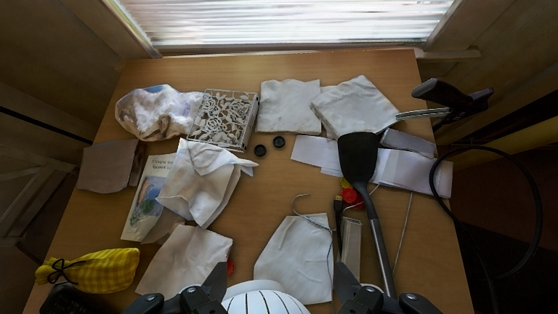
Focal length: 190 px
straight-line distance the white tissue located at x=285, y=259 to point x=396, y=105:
45.7 centimetres.
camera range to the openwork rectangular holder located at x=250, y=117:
46.7 centimetres.
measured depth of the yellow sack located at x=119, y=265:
36.2 centimetres.
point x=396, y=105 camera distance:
47.8 centimetres.
